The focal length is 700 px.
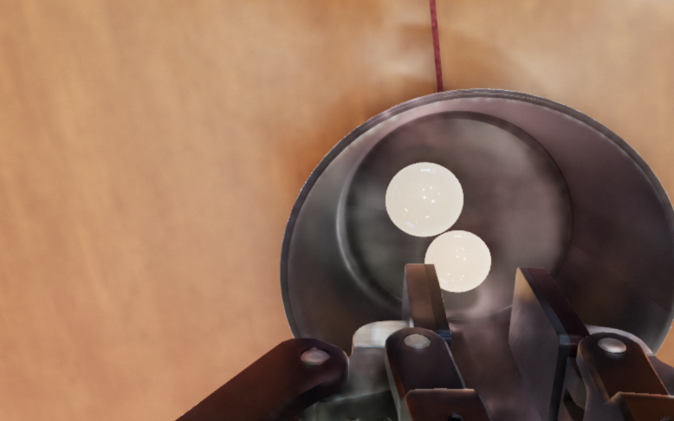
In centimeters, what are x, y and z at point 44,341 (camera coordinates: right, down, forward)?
(-8.5, 3.8, 20.8)

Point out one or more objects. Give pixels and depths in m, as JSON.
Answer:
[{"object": "small white disc", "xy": [462, 251], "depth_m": 0.185}]

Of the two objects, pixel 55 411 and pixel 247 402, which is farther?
pixel 55 411

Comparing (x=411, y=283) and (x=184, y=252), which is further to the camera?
(x=184, y=252)

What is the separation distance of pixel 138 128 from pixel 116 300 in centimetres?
5.1

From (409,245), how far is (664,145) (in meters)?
0.073

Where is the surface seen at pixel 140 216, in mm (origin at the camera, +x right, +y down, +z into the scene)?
(-54, 2, 195)

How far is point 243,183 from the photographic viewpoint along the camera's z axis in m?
0.191

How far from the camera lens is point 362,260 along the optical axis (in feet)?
0.638

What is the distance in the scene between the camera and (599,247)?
0.179 meters

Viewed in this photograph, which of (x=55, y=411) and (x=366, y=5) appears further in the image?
(x=55, y=411)

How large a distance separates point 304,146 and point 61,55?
2.58 inches

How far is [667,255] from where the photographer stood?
154 millimetres

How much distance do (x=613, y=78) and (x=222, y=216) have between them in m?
0.110

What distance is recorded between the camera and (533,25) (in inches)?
6.95

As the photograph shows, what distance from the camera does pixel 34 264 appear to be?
0.657 ft

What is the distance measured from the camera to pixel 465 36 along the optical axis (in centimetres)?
17.8

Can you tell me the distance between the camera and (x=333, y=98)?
0.602 ft
